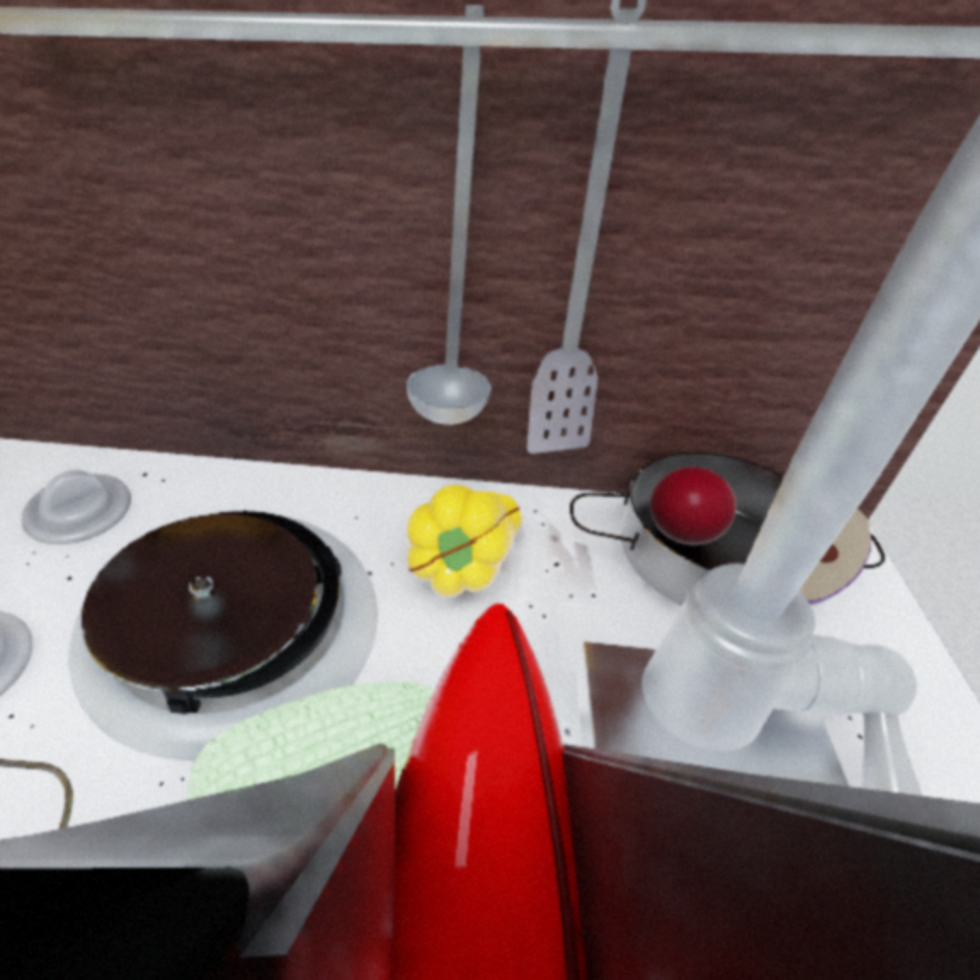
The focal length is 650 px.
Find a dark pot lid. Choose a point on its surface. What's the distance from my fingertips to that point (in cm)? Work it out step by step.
Where the fingertips would meet: pixel (460, 776), depth ≈ 8.3 cm
Dark pot lid: pixel (215, 633), depth ≈ 25.2 cm
Ahead = object depth − fingertip depth = 25.2 − 8.3 = 16.9 cm
Right of the fingertips ≈ -7.8 cm
Down from the fingertips ≈ 1.9 cm
Total distance = √(ahead² + right² + down²) = √(16.9² + (-7.8)² + 1.9²) = 18.7 cm
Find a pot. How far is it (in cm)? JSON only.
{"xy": [31, 764], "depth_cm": 15.4}
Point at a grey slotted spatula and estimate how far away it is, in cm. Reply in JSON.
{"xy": [572, 325], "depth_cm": 28.2}
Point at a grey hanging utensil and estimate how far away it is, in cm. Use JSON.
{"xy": [446, 383], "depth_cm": 31.8}
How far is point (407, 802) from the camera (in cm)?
7.2
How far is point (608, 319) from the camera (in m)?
0.292
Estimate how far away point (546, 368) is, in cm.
29.9
